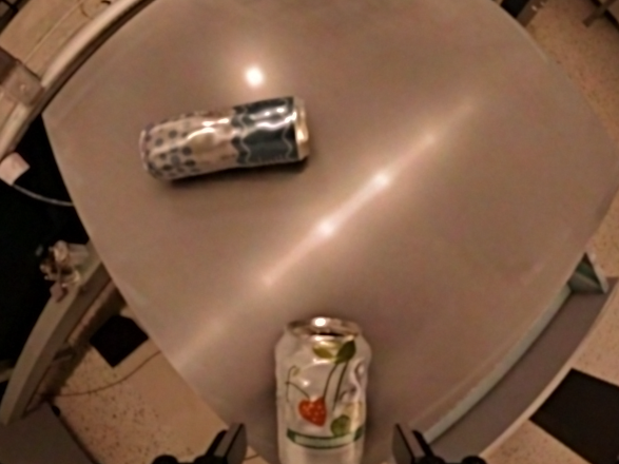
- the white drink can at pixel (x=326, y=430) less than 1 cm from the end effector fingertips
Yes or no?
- No
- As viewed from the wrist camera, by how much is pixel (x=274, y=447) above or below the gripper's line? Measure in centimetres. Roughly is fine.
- It's 7 cm down.
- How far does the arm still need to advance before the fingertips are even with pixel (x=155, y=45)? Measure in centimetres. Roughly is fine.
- 8 cm ahead.
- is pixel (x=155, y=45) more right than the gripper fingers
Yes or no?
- No
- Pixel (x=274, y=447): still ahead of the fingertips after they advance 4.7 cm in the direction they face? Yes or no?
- Yes
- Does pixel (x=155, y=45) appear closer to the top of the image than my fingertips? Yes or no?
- Yes.
